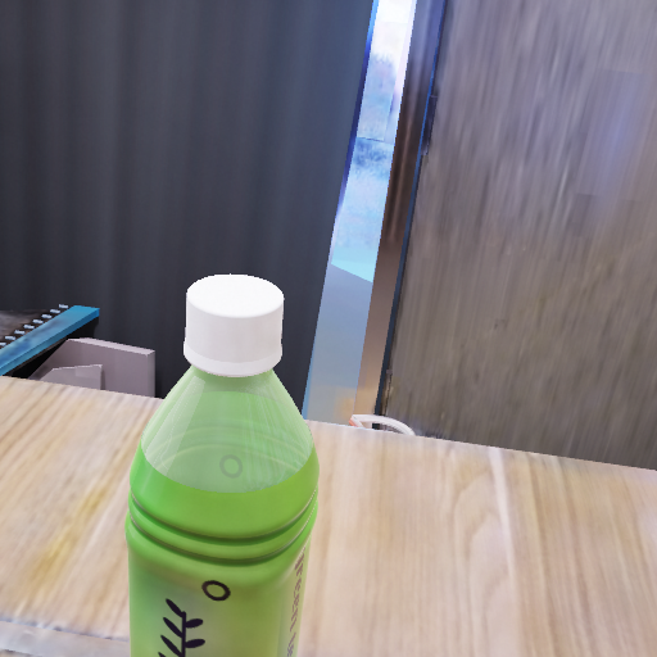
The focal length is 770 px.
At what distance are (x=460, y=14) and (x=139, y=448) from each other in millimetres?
1454

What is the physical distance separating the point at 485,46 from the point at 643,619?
4.377 ft

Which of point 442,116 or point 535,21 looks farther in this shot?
point 442,116

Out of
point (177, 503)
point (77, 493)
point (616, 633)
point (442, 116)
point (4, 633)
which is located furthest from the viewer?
point (442, 116)

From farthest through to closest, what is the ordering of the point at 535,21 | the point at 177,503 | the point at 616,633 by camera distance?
the point at 535,21, the point at 616,633, the point at 177,503

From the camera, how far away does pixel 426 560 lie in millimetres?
440

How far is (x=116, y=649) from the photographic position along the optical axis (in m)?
0.36

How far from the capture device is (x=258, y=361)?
0.23 m

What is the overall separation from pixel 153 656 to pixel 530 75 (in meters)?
1.49

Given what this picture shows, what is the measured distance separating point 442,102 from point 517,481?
4.005 feet

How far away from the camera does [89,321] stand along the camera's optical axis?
5.767ft

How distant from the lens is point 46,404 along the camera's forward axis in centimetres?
53.7

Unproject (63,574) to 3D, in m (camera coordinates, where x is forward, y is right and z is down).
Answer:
(0.403, -0.140, 0.129)

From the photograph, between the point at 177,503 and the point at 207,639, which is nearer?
the point at 177,503

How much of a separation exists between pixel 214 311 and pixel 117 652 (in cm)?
22.3

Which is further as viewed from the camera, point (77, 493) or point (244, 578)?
point (77, 493)

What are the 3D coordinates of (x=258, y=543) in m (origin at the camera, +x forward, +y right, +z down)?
(0.243, -0.022, 0.068)

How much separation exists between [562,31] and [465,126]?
0.842 ft

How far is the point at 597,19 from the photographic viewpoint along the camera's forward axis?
1.49m

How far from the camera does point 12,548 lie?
1.363 feet

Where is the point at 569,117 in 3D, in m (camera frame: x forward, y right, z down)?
(1.575, 0.495, -0.434)

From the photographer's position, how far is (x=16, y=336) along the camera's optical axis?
1667 millimetres

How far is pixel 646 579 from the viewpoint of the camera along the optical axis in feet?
1.46
